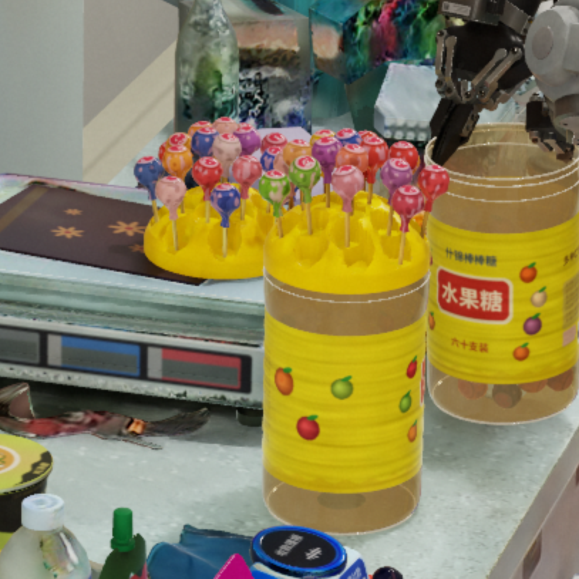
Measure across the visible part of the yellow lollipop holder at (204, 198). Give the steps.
Actual span ≈ 14.2 cm
Opposite edges: (193, 277), (215, 121)
Span in pixels = √((215 − 193)² + (277 − 121)²) = 158 px
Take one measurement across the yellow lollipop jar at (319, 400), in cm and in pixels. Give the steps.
Actual span ≈ 13.1 cm
Opposite edges: (263, 399), (423, 403)
Span in pixels = √((423 − 263)² + (403 − 399)²) = 160 px
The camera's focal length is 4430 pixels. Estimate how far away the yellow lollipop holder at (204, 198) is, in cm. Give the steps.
Depth = focal length × actual span ÷ span in pixels = 4430 × 14.2 ÷ 158 = 398.1 cm
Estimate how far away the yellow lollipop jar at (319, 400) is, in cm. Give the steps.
Depth = focal length × actual span ÷ span in pixels = 4430 × 13.1 ÷ 160 = 362.7 cm
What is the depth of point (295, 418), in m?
3.597
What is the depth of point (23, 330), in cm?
380.7
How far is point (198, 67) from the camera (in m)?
4.316
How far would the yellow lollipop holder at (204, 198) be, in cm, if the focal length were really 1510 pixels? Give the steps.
Depth = focal length × actual span ÷ span in pixels = 1510 × 14.2 ÷ 158 = 135.7 cm
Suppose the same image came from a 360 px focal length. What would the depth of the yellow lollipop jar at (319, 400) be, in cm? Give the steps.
Depth = focal length × actual span ÷ span in pixels = 360 × 13.1 ÷ 160 = 29.5 cm
